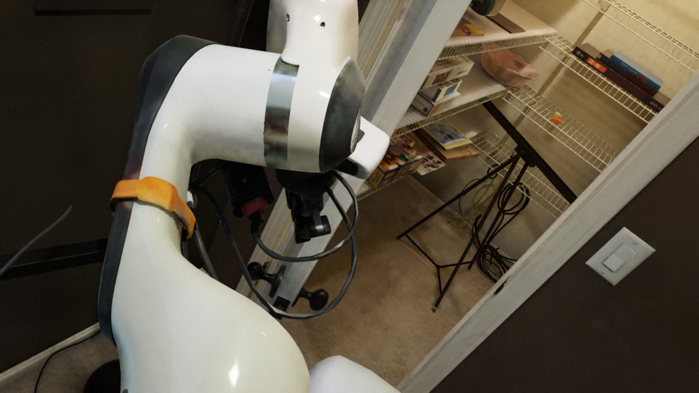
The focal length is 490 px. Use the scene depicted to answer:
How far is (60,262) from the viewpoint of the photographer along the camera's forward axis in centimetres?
59.1

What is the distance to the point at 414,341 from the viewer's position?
2.202 metres

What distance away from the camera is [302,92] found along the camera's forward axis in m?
0.374

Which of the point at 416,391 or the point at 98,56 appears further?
the point at 416,391

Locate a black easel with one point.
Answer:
(522, 149)

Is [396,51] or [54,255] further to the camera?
[396,51]

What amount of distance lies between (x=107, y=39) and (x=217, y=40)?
0.276m

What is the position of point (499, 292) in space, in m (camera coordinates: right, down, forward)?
(0.376, 0.242, 1.229)

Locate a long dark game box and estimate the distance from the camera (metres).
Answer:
(590, 59), 2.155 metres

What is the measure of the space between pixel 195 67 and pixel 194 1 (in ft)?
2.424

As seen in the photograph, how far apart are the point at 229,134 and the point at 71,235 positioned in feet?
3.393

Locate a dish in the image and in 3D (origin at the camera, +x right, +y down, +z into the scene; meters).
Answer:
(497,64), at (0.689, -0.618, 2.287)

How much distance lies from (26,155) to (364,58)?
0.774m

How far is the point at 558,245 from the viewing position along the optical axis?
1.107 metres

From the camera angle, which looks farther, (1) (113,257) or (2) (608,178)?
(2) (608,178)

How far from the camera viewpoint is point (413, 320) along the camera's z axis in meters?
2.292

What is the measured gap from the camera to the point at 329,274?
2284 millimetres

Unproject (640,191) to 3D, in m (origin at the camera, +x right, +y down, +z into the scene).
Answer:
(0.580, -0.010, 0.978)

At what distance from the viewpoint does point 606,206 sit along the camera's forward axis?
3.356 ft

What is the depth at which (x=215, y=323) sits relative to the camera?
27.5 centimetres
